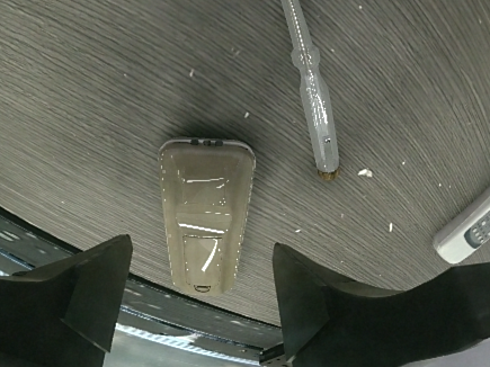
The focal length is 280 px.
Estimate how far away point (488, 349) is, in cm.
33.8
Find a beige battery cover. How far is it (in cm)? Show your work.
Position in the image: (206, 251)
Edges: (184, 261), (220, 264)
Span in the image = √((220 - 184)² + (264 - 261)²) = 36 px
True span ≈ 2.4 cm
Distance from the camera = focal length · true span / span in the image = 280 · 2.4 / 36 = 18.7 cm
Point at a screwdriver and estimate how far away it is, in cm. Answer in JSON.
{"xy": [321, 133], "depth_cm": 13.0}
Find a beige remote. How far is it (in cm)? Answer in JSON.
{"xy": [193, 188], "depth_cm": 14.3}
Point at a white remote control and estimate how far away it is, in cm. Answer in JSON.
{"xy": [489, 208], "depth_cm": 15.4}
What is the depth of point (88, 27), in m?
0.106
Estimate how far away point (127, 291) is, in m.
0.259
